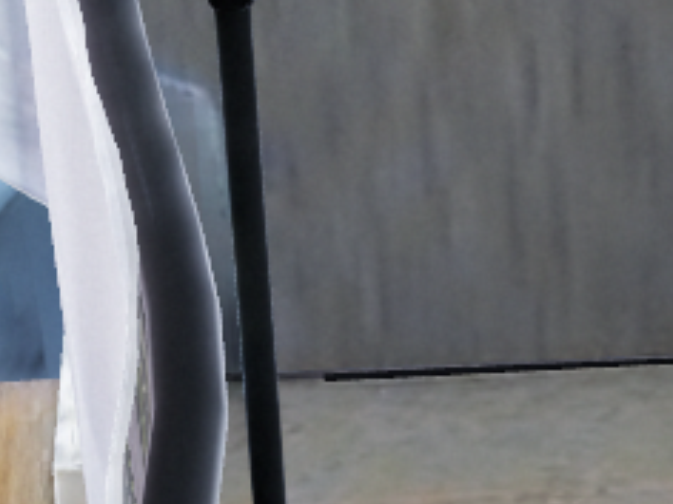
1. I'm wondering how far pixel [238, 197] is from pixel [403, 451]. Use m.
1.45 m
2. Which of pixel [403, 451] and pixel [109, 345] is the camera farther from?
Pixel [403, 451]
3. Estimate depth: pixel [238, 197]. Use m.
2.47 m
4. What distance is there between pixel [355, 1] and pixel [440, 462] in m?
0.46 m
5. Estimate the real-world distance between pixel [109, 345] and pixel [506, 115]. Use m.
2.83 m
